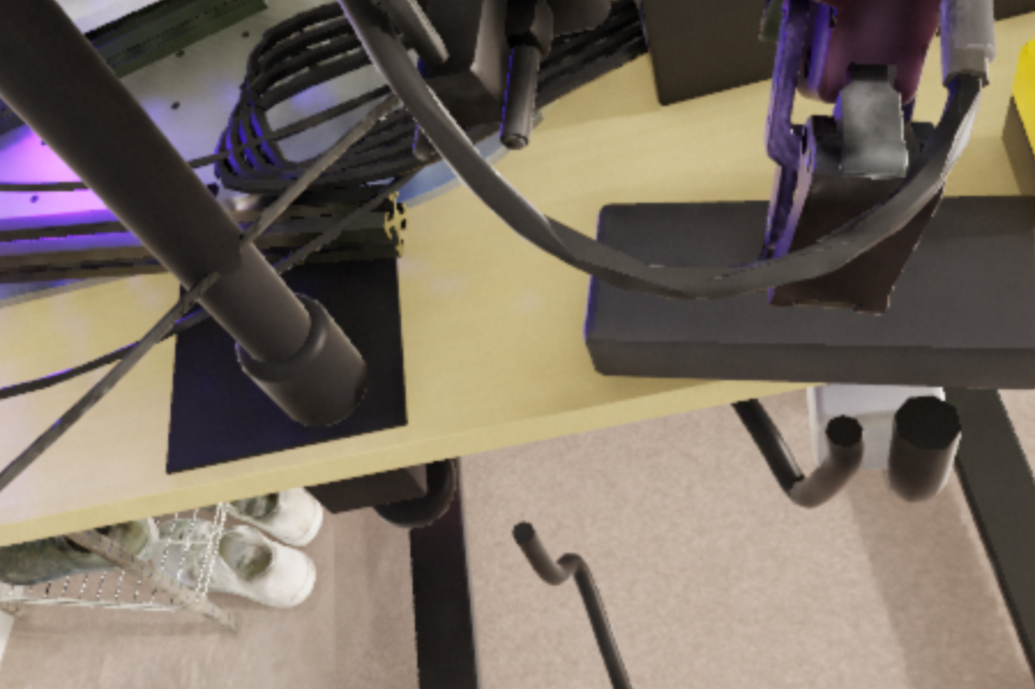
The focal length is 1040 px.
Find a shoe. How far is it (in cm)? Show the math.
Position in the image: (252, 565)
Edges: (257, 601), (270, 541)
Apparent size = sqrt((270 - 257)**2 + (601 - 541)**2) = 61 px
Real size ~ 9.3 cm
Distance = focal length * real size / apparent size = 1040 * 9.3 / 61 = 158.6 cm
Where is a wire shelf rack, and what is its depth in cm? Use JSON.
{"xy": [111, 549], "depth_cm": 126.5}
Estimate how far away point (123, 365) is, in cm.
33.0
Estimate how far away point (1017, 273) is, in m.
0.355
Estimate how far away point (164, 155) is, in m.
0.312
